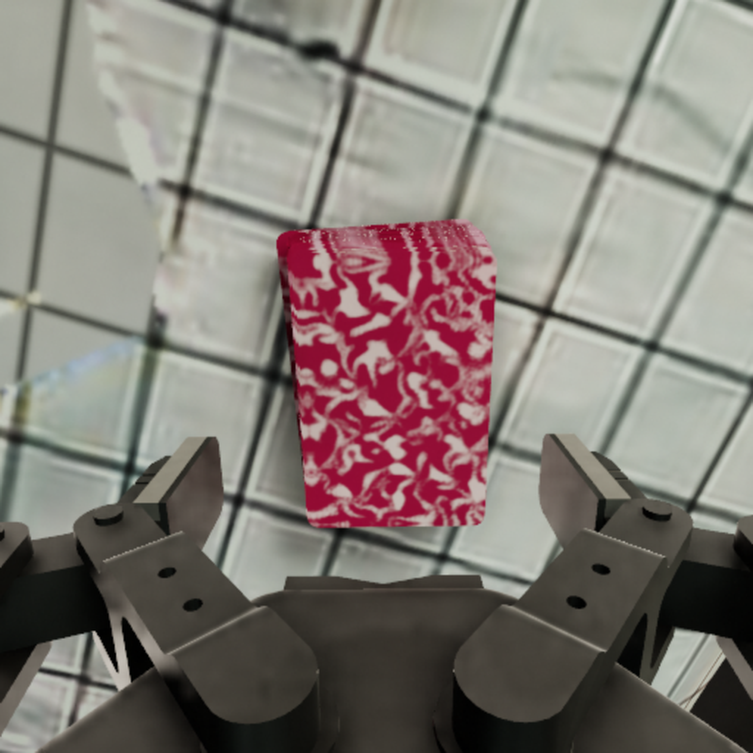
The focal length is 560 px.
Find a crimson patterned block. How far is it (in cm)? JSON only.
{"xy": [383, 297], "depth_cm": 16.0}
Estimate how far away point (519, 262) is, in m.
0.173
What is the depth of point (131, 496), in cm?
12.1
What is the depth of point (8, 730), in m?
0.227
